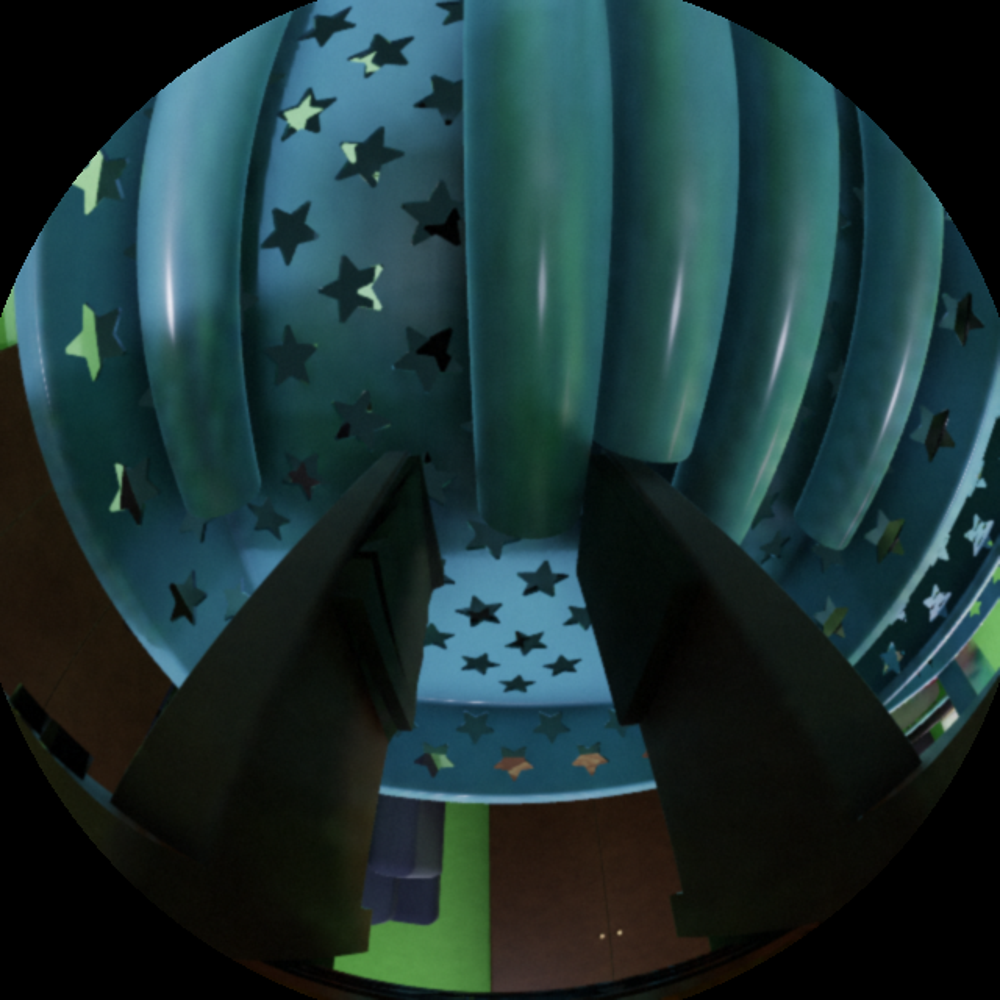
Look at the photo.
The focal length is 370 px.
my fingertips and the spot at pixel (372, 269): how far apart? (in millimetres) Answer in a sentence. The distance from the fingertips to the spot at pixel (372, 269) is 59 mm.
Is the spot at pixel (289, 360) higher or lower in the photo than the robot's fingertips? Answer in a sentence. The spot at pixel (289, 360) is higher in the photo.
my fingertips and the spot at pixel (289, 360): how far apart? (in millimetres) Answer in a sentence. The distance from the fingertips to the spot at pixel (289, 360) is 63 mm.
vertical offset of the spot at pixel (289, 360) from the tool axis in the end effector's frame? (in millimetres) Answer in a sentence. The gripper's vertical error to the spot at pixel (289, 360), expressed in its own frame, is 30 mm up.
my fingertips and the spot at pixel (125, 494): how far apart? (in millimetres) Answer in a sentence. The distance from the fingertips to the spot at pixel (125, 494) is 380 mm.
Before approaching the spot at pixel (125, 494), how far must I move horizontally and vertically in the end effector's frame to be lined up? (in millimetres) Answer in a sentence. To line the gripper up with the spot at pixel (125, 494) in its own frame, it should move 348 mm left and 57 mm down.
